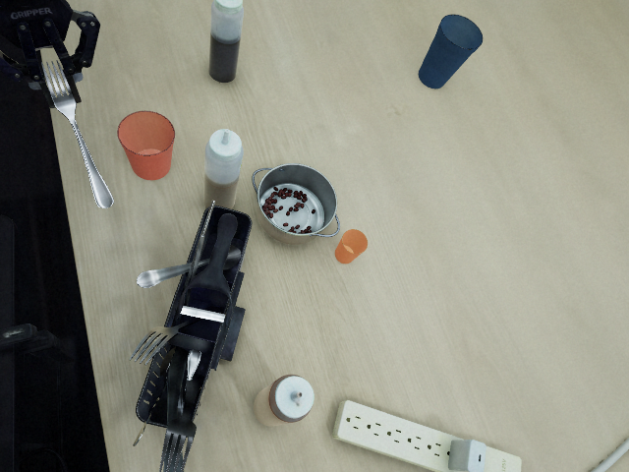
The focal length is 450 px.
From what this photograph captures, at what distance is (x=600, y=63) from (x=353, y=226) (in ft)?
2.703

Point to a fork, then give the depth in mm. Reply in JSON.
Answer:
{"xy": [98, 186], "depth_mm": 564}

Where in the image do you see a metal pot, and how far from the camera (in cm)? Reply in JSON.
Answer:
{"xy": [299, 175], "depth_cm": 71.1}

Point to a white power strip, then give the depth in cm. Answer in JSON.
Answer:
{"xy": [433, 442], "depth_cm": 59.6}

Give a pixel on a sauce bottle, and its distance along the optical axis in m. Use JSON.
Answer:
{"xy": [227, 38], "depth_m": 0.697}

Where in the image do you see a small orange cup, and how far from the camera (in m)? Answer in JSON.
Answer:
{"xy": [354, 246], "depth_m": 0.704}

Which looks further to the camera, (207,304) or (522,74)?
(522,74)

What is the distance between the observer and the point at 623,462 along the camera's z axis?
0.677m

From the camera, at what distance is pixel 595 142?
962mm

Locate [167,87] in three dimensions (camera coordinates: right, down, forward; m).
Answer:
(-0.247, -0.250, 0.754)

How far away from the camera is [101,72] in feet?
2.409

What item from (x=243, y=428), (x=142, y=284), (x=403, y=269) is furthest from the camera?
(x=403, y=269)

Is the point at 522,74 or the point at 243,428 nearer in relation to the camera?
the point at 243,428

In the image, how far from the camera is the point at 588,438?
26.76 inches

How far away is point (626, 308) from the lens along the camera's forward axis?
0.799 m

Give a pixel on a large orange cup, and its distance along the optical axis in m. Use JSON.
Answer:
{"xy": [141, 146], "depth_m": 0.685}

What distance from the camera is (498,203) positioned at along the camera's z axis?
82.7 cm

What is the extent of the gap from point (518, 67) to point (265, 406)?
91.6 cm

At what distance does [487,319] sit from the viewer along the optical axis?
2.369ft

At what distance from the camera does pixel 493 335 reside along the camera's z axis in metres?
0.712

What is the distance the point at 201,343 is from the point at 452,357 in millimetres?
382

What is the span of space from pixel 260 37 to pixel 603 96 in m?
0.793

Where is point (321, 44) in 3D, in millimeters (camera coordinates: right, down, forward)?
(14, -376, 882)
